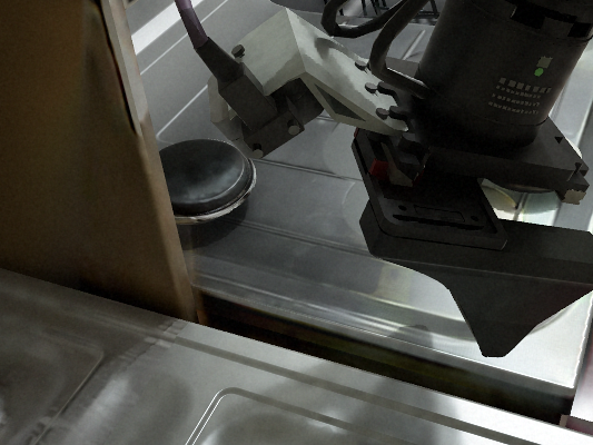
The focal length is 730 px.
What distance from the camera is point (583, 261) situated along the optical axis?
284mm

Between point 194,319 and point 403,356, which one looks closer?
point 403,356

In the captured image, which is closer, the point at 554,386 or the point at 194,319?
the point at 554,386

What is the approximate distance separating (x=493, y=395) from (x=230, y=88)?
250 mm

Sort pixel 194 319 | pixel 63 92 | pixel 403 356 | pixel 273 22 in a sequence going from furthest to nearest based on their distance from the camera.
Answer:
pixel 194 319, pixel 403 356, pixel 63 92, pixel 273 22

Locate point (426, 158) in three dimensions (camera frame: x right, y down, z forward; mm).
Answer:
(48, -24, 271)

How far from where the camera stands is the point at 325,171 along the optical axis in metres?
0.561

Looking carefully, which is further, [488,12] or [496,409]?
[496,409]

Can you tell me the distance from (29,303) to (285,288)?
16.2cm

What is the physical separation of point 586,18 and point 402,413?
21.3 cm

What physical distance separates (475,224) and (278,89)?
0.296 ft

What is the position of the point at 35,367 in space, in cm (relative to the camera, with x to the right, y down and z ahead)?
(-15.4, 8.6, 43.5)

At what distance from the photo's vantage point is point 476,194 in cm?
29.3

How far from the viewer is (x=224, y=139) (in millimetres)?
607

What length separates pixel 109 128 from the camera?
373 mm

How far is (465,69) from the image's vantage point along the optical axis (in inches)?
10.92

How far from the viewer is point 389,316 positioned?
0.434m

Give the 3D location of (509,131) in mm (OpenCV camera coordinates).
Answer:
(83, -35, 287)

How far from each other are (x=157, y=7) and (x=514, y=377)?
0.578 meters

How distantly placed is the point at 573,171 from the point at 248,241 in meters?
0.258

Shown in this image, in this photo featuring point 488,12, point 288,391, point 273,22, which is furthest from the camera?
point 288,391

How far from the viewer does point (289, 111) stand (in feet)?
0.896

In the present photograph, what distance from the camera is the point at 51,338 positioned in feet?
1.457
